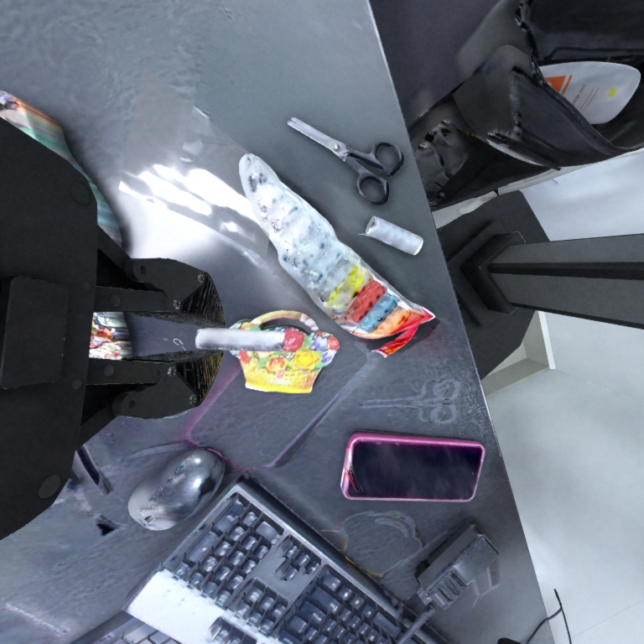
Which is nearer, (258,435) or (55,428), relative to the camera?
(55,428)

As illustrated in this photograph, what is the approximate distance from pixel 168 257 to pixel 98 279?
184 millimetres

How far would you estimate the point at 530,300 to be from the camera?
69.3 centimetres

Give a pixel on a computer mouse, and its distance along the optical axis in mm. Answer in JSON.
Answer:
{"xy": [192, 487], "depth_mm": 280}

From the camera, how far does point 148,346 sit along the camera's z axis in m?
0.277

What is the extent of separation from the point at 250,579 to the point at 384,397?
254 millimetres

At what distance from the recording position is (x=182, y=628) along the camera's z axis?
293 mm

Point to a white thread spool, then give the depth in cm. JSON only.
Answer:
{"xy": [202, 337], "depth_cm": 18.5}

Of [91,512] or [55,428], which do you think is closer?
[55,428]

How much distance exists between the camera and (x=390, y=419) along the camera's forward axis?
335 mm

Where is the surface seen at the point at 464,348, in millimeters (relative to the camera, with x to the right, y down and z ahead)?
(167, 31, 330)

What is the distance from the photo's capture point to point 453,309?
1.043 ft

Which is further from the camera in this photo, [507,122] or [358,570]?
[358,570]

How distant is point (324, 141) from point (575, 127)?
0.796 ft

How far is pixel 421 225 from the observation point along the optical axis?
0.961 ft

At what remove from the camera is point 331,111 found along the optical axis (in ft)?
0.848

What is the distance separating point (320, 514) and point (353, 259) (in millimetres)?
310

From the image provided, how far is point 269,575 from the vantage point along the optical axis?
32.2 cm

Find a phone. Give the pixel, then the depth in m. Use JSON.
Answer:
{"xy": [412, 480], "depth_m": 0.340}

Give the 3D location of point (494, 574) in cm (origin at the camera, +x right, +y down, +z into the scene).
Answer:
(25.6, 37.5, 41.6)
